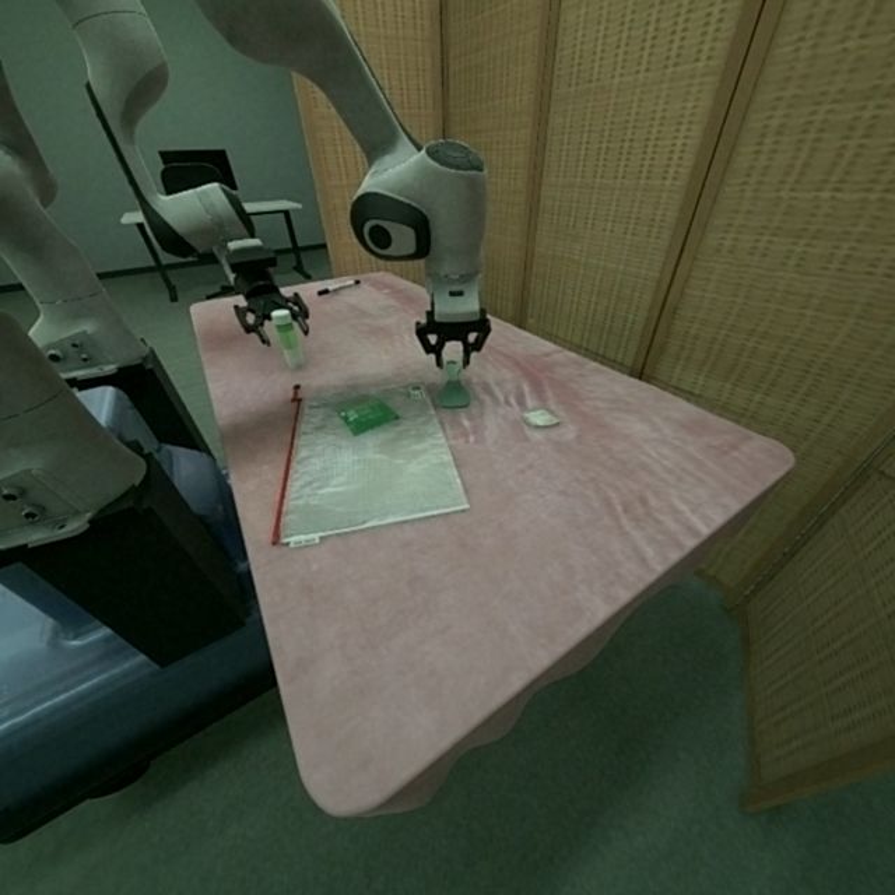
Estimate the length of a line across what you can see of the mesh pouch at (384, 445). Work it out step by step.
True span ≈ 24.1 cm
Edges: (285, 468), (441, 433)
Span in pixels = sqrt((441 - 285)^2 + (468 - 433)^2) = 160 px
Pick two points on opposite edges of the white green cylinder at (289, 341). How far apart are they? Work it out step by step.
True span ≈ 11.7 cm
Edges: (279, 310), (298, 367)
Span in pixels = sqrt((298 - 279)^2 + (367 - 310)^2) = 60 px
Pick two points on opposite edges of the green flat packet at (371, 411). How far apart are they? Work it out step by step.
True span ≈ 8.5 cm
Edges: (345, 423), (388, 405)
Span in pixels = sqrt((388 - 345)^2 + (423 - 405)^2) = 47 px
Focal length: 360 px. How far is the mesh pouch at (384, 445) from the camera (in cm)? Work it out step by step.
Depth = focal length * true span / span in pixels = 360 * 24.1 / 160 = 54.2 cm
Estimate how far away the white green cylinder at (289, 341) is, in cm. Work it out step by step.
Depth = focal length * true span / span in pixels = 360 * 11.7 / 60 = 70.2 cm
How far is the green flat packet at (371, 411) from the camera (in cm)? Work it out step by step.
Depth = focal length * true span / span in pixels = 360 * 8.5 / 47 = 65.1 cm
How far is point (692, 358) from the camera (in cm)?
90.6
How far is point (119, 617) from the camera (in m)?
0.548
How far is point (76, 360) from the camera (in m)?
0.750
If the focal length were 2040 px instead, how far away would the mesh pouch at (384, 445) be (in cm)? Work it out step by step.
Depth = focal length * true span / span in pixels = 2040 * 24.1 / 160 = 307.3 cm
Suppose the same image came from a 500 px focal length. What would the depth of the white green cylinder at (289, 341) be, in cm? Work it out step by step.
Depth = focal length * true span / span in pixels = 500 * 11.7 / 60 = 97.5 cm
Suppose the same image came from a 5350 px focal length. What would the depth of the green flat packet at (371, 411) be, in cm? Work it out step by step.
Depth = focal length * true span / span in pixels = 5350 * 8.5 / 47 = 967.6 cm
